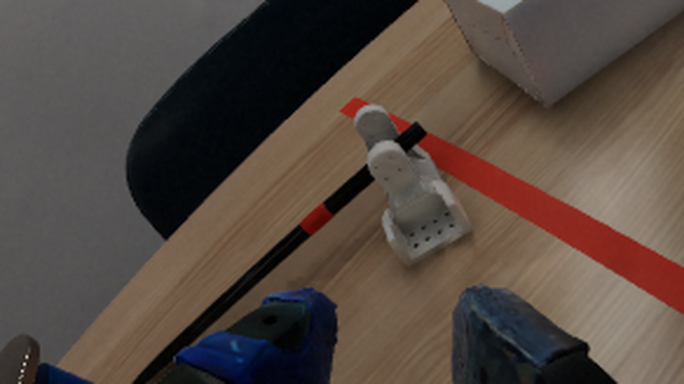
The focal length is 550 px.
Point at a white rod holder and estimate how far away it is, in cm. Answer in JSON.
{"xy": [408, 232], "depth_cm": 33.6}
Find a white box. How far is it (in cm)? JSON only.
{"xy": [511, 26], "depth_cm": 30.3}
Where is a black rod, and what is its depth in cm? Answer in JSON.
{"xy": [338, 202], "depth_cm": 34.7}
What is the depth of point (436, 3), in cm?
52.5
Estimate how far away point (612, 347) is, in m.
0.232
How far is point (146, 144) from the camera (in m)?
0.530
